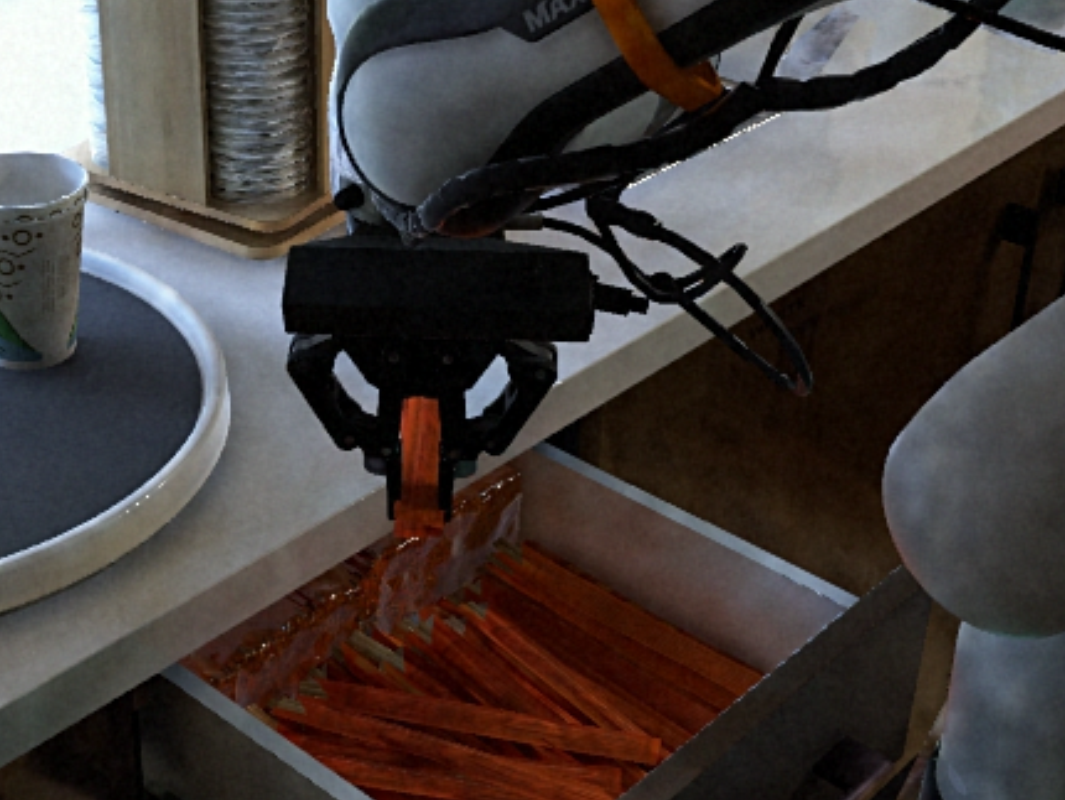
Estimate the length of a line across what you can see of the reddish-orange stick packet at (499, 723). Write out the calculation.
True span ≈ 22.3 cm
Edge pixels: (297, 687), (658, 752)
Span in pixels = √((658 - 297)² + (752 - 687)²) = 367 px
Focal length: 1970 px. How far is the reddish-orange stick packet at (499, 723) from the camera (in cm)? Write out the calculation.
Depth = focal length × true span / span in pixels = 1970 × 22.3 / 367 = 119.7 cm
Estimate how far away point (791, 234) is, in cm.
150.2
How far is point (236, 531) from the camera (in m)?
1.15
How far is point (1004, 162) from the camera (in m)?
1.74
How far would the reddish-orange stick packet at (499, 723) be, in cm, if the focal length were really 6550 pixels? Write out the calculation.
Depth = focal length × true span / span in pixels = 6550 × 22.3 / 367 = 398.0 cm
